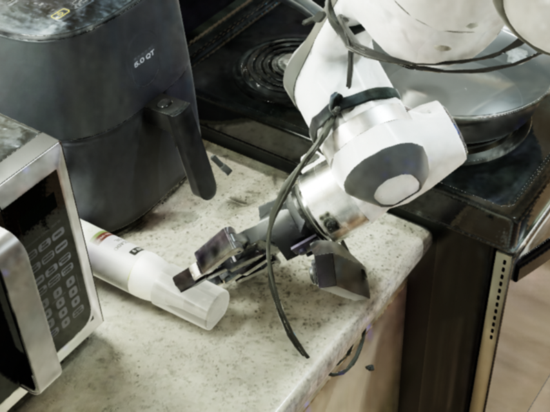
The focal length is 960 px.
**Question:** What distance separates the cooking oil bottle at (x=141, y=272) from pixel (x=18, y=237) in centimeters? Answer in a sentence.
**Answer:** It comes to 22.3 centimeters.

**Question:** How far are pixel (x=140, y=103) and pixel (x=430, y=140) from each other in centimeters? Answer in a sentence.
**Answer:** I get 37.3 centimeters.

**Question:** Pixel (x=18, y=237) nearer to the lens than pixel (x=76, y=362)?
**Answer:** Yep

**Question:** What's the range from the camera to the cooking oil bottle at (x=141, y=272) in centimeters? Tell me briefly.
**Answer:** Maybe 110.2 centimeters.

**Question:** what is distance of pixel (x=61, y=134) to the camera
Use centimeters. Tell me briefly.
**Answer:** 111.0 centimeters, roughly.

**Question:** If I'm looking through this camera, how far away is pixel (x=430, y=140) in centimeters? Tell me briefly.
**Answer:** Roughly 96.3 centimeters from the viewpoint.

**Question:** Given 70 centimeters, is pixel (x=140, y=103) nearer the camera than that?
**Answer:** Nope

**Question:** In this photo, does pixel (x=296, y=351) lie less than 70 centimeters from the point the shot was taken from?
**Answer:** Nope

